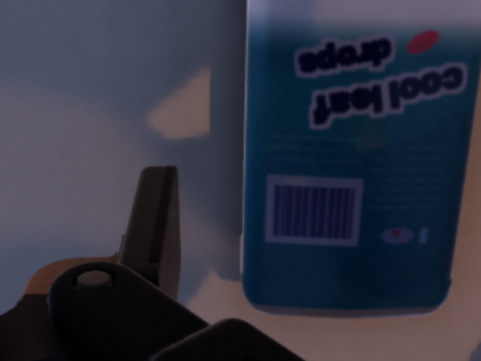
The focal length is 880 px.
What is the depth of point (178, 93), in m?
0.249
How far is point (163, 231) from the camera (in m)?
0.131
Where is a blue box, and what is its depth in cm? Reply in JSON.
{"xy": [317, 202], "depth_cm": 22.7}
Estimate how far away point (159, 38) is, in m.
0.242
